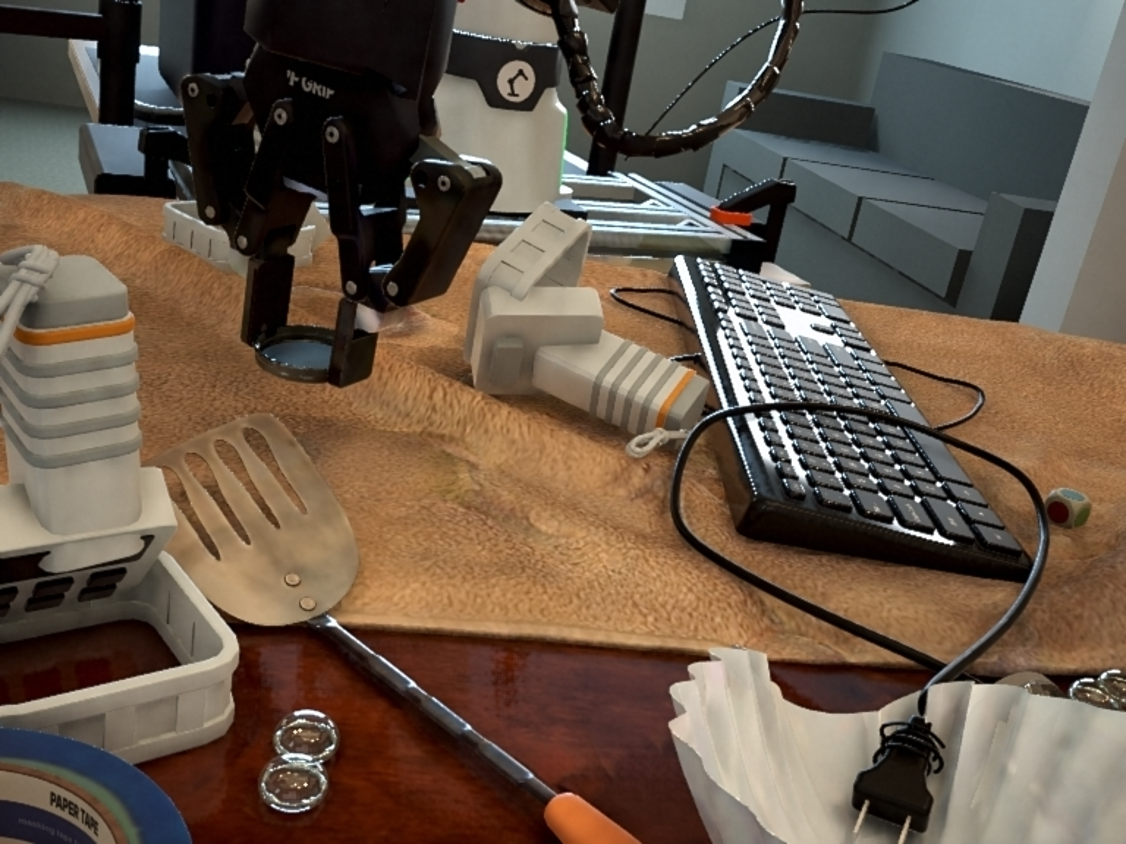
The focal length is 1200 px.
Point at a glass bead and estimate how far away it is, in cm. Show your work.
Location: (298, 774)
Opposite edges: (258, 782), (328, 782)
Span in the image = 328 - 258 = 70 px
True span ≈ 1.9 cm
Distance = focal length * true span / span in the image = 1200 * 1.9 / 70 = 32.6 cm
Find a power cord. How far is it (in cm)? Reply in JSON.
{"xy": [896, 796], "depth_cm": 35.3}
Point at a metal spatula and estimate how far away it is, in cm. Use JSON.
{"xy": [310, 567], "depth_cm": 42.4}
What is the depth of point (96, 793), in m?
0.280
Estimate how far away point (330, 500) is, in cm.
44.8
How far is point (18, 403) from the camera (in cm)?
32.7
